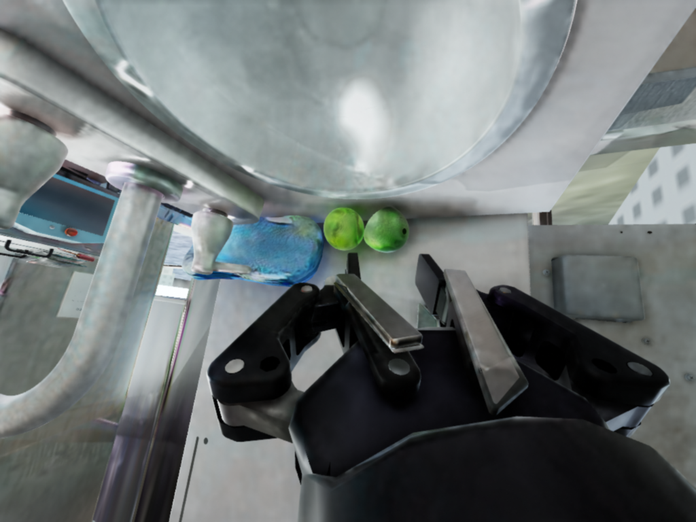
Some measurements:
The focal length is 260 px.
how far away is pixel (667, 268) from the camera in this shot
In centimeters, please. Number only. -> 35.3
how far is it the toy lime at (351, 233) to pixel (103, 188)
In centimeters, please. Number only. -> 153.7
Give me the depth of pixel (659, 245). In centimeters, please. Number only. -> 36.1
what is distance of the toy lime at (351, 233) to the camera
In centimeters, please. Number only. -> 19.5
Pixel (551, 345) vs pixel (61, 191): is the first one farther from the camera? Return a boolean. -> false
At what distance from the camera does pixel (507, 407) appear? In centimeters, please. Number only. -> 6.9
